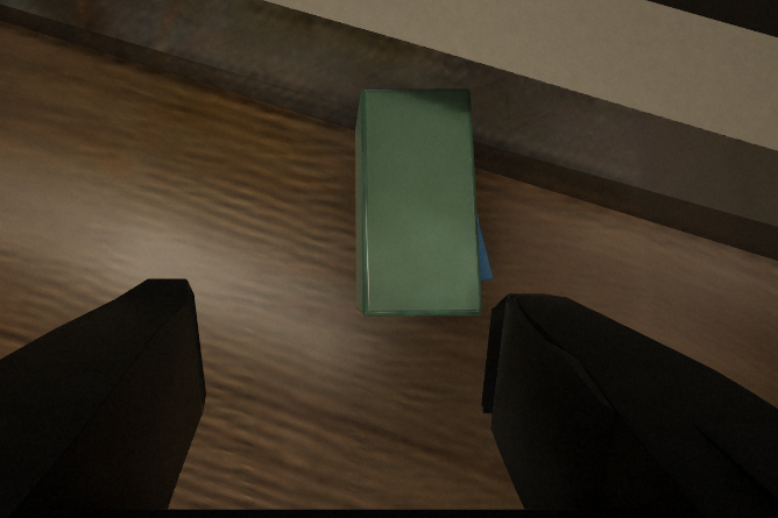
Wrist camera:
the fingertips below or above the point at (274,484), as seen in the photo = above
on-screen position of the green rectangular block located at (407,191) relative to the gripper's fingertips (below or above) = above
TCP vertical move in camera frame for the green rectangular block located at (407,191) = up
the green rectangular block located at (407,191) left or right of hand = right
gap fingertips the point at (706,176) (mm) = 181
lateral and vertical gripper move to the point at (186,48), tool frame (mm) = 63 to the left and 60 up
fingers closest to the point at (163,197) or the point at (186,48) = point at (163,197)
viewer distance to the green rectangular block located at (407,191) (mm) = 115
